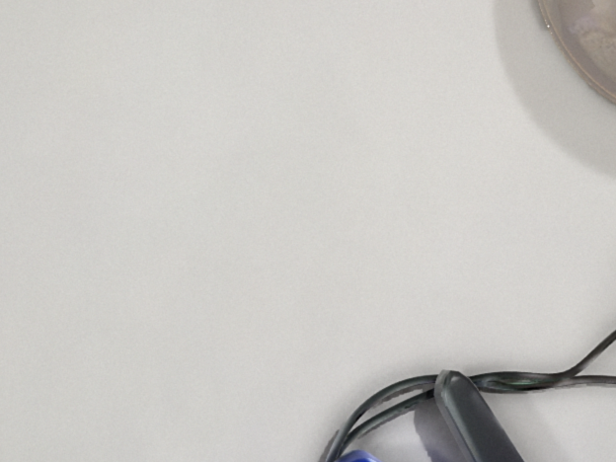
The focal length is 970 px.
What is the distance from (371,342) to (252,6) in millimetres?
132

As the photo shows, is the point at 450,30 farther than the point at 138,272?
Yes

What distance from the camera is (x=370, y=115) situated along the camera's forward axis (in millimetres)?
366

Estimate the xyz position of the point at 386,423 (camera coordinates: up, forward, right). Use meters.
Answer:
(-0.070, 0.349, 0.029)

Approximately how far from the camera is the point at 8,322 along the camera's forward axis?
332 mm

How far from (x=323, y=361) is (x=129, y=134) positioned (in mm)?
107

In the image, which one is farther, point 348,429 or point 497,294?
point 497,294

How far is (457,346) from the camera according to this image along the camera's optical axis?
35.8cm

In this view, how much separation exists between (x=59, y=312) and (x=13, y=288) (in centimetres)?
1.8

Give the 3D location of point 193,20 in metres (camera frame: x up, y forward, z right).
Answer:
(0.078, 0.360, -0.042)

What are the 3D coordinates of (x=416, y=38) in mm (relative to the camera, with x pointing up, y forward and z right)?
(74, 374, 42)

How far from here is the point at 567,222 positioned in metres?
0.37

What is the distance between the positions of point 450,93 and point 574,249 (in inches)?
3.02

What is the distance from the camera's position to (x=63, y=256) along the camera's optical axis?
0.34 m

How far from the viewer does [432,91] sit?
0.37 metres

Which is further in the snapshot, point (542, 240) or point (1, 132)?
point (542, 240)

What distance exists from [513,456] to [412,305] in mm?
66

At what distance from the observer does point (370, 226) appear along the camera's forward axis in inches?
14.15

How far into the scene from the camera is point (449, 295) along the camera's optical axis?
361 mm

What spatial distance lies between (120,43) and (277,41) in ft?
0.19

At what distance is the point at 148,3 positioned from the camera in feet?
1.17
